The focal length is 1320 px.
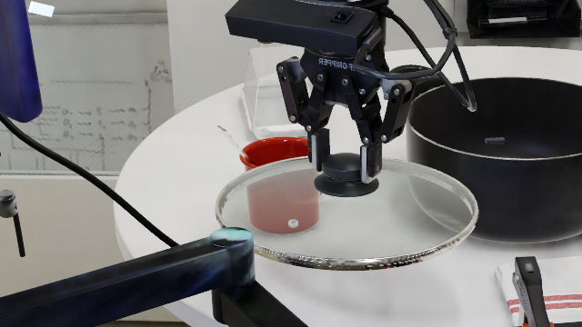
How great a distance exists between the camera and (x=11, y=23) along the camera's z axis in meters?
0.673

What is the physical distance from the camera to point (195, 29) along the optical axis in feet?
7.972

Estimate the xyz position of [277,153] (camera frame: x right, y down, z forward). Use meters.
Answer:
(-0.015, -0.012, 1.473)

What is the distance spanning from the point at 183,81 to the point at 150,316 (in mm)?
521

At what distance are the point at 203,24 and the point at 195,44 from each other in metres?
0.043

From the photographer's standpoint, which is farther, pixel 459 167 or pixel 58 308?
pixel 459 167

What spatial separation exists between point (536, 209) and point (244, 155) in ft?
1.016

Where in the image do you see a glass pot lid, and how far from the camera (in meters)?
(285, 230), 1.170 meters

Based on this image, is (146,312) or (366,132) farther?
(146,312)

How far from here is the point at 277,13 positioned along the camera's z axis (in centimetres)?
109.9

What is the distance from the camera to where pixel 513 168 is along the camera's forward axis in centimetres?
133.4

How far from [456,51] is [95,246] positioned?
1.696 meters

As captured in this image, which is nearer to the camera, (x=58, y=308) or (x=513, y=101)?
(x=58, y=308)

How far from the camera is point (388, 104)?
45.72 inches

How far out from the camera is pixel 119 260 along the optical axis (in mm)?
2643

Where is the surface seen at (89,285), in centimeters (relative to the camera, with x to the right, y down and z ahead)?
(-11.6, 7.0, 75.9)

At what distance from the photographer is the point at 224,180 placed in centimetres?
156.7

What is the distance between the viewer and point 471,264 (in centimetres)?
135.6
